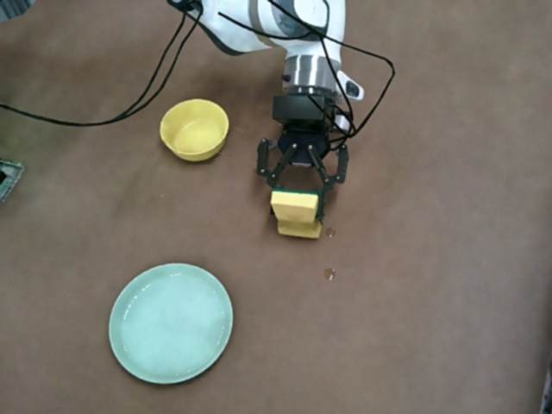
Prompt: Depth reading at the plate at (x=168, y=341)?
(A) 1817 millimeters (B) 873 millimeters (C) 202 millimeters (D) 420 millimeters
Response: B

Prompt: What's the distance to the spot at pixel (x=263, y=42) from the camera position?
(A) 3244 millimeters (B) 443 millimeters (C) 1671 millimeters (D) 861 millimeters
Response: D

Prompt: How far would I have to move to get from the small yellow dish at (x=191, y=128) to the plate at (x=168, y=341) in a straight line?
(A) 827 millimeters (B) 395 millimeters
Response: B

Prompt: I'd like to know which is nearer the camera: the spot at pixel (x=134, y=299) or the spot at pixel (x=385, y=129).
(A) the spot at pixel (x=385, y=129) (B) the spot at pixel (x=134, y=299)
Response: B

Prompt: How far off is the small yellow dish at (x=191, y=128) from whoever took this picture?
(A) 1068 millimeters (B) 3526 millimeters (C) 1940 millimeters
Response: A

Prompt: Estimate the camera's range to the spot at pixel (x=32, y=128).
(A) 4413 millimeters (B) 2191 millimeters (C) 8888 millimeters (D) 1088 millimeters
Response: D

Prompt: Measure the spot at pixel (x=179, y=3) to the spot at pixel (x=500, y=121), straight line.
(A) 1088 millimeters (B) 603 millimeters (C) 3541 millimeters (D) 1963 millimeters
Response: B

Prompt: Of the spot at pixel (x=179, y=3) and the spot at pixel (x=500, y=121), which one is farther from the camera?
(A) the spot at pixel (x=179, y=3) (B) the spot at pixel (x=500, y=121)
Response: B

